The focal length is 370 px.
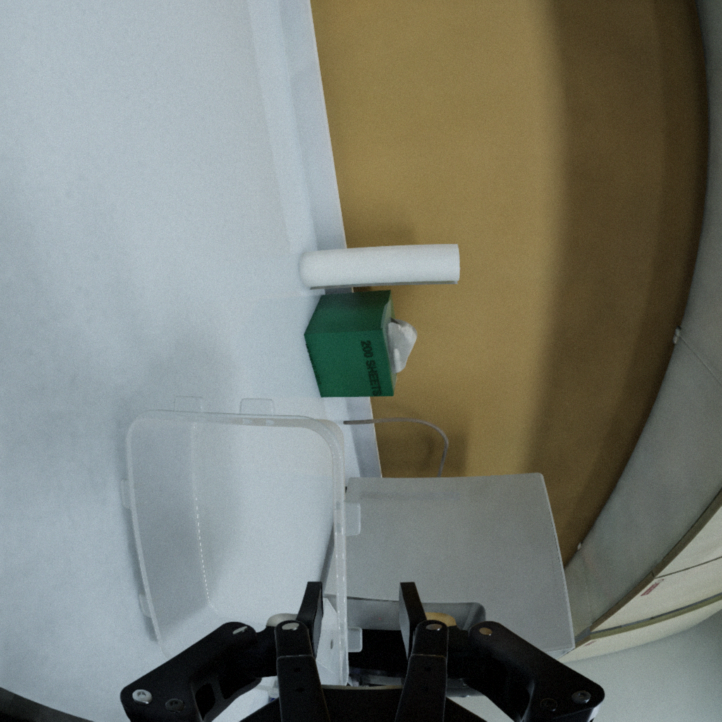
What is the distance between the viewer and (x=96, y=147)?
144 millimetres

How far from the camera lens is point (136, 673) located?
0.14 metres

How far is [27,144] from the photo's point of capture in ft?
0.33

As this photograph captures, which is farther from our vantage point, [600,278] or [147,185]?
[600,278]

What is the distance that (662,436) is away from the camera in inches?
23.25

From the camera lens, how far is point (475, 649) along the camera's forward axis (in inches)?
3.79

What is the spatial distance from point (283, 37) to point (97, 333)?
0.50 m

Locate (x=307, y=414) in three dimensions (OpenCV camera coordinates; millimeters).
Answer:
(-75, 75, 500)

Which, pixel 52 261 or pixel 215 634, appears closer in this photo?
pixel 215 634

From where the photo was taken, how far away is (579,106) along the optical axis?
381mm

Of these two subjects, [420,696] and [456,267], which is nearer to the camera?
[420,696]

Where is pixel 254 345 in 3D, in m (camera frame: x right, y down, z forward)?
(-0.106, -0.016, 0.352)

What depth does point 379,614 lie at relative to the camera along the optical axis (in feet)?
1.62

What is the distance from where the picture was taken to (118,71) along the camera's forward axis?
142 millimetres

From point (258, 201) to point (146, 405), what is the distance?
25.2 centimetres

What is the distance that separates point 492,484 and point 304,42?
0.78 m

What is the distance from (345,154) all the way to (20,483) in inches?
21.27

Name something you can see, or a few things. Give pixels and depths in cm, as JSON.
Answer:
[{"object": "white roll", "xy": [424, 261], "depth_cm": 45.3}, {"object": "green tissue box", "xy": [335, 343], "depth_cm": 49.6}, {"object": "thin grey-brown rod", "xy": [357, 422], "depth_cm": 69.3}, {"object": "cabinet door", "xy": [710, 573], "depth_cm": 50.3}]
